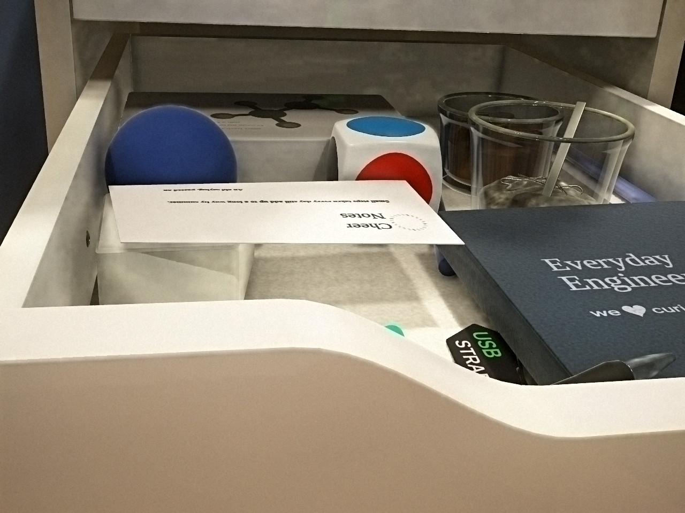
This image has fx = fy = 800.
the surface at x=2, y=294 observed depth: 8.0 in.
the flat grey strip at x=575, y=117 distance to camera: 16.8 in.
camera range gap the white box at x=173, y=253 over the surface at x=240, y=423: 6.7 in.
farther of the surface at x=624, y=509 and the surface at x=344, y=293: The surface at x=344, y=293.
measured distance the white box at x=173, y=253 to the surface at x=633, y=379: 6.4 in.
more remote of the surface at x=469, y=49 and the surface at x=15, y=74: The surface at x=15, y=74.
